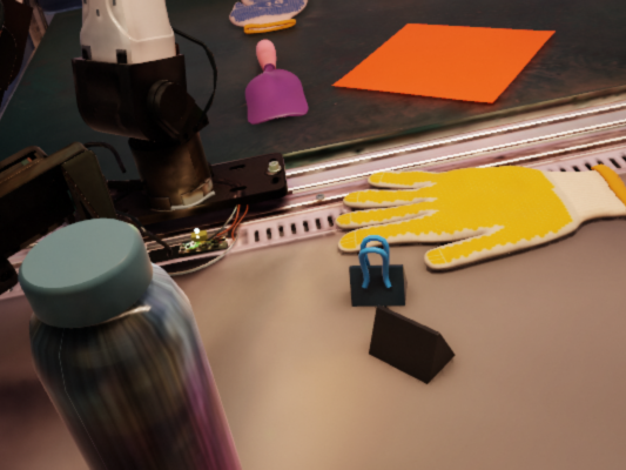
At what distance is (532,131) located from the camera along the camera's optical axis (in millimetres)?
732

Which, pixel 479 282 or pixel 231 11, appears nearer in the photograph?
pixel 479 282

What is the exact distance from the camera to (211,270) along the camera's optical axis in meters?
0.624

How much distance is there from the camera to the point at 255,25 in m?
1.073

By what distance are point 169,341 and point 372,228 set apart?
0.325 meters

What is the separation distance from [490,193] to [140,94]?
0.300m

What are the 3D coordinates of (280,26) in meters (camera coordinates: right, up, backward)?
(-0.047, 0.301, -1.074)

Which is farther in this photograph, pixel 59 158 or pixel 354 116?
pixel 354 116

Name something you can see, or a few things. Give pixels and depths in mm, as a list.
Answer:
- black triangular block (422,341): 481 mm
- yellow glove (436,213): 619 mm
- binder clip (392,283): 546 mm
- purple shovel (268,91): 857 mm
- drinking bottle (163,407): 328 mm

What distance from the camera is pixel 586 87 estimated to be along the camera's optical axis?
78.2cm

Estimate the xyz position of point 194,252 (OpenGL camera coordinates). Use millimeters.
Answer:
(-105, -15, -655)

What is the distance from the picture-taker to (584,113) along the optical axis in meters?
0.745

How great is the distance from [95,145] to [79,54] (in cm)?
51.2

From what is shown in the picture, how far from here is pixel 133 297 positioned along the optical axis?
31.0 centimetres

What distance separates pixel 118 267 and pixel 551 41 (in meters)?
0.732

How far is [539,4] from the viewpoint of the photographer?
993mm

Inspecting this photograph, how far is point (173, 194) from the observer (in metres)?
0.665

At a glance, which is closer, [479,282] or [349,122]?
[479,282]
